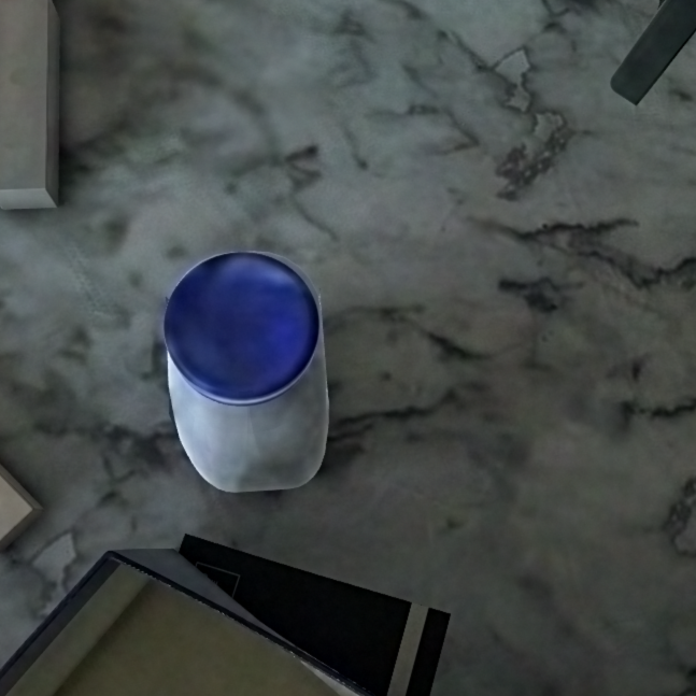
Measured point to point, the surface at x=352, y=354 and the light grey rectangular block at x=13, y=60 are 19.2 cm apart.
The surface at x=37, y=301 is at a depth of 32.4 cm.
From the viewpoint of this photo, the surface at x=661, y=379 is 33.9 cm away.
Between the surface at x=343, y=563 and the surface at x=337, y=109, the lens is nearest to the surface at x=343, y=563.
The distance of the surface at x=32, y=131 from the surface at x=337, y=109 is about 13.4 cm.
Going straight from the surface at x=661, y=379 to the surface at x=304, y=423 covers 19.7 cm.
